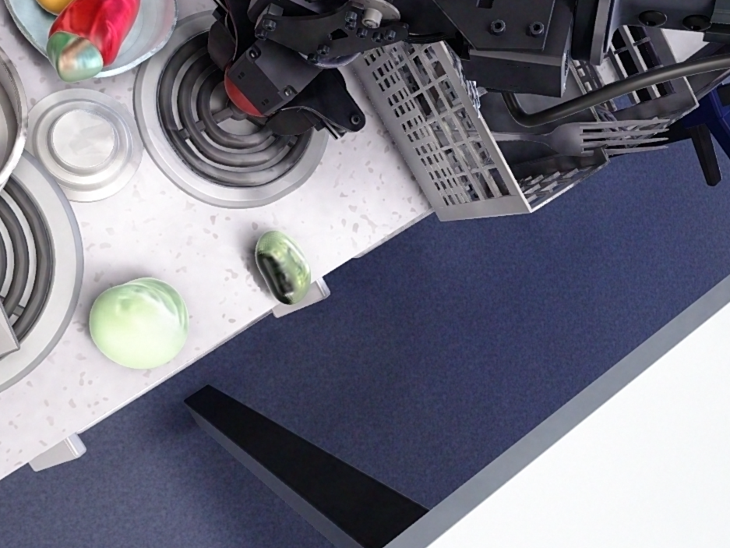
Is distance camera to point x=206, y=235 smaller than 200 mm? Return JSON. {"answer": false}
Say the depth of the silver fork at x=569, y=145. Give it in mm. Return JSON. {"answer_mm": 438}
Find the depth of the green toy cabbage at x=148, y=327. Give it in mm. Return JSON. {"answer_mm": 387}
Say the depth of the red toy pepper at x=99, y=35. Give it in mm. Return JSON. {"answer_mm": 382}
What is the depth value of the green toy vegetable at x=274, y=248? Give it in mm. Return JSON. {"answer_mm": 431}
